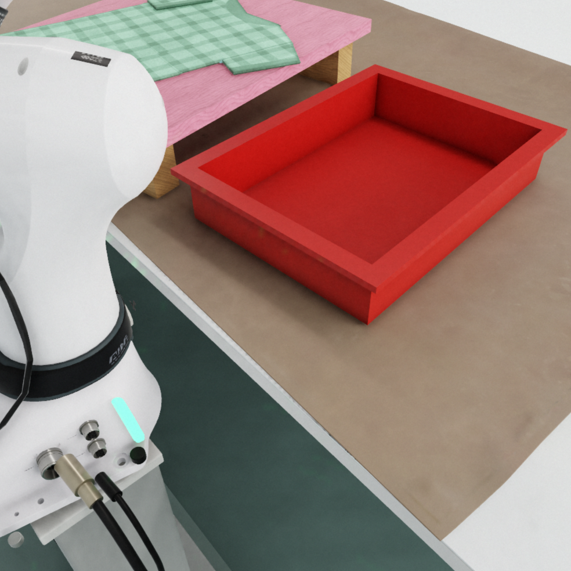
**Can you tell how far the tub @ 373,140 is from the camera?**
84 centimeters.

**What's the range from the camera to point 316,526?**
121 centimeters.

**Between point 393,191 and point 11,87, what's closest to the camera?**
Point 11,87.

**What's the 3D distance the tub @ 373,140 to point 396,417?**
46 centimeters.

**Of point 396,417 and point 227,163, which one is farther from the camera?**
Point 227,163.

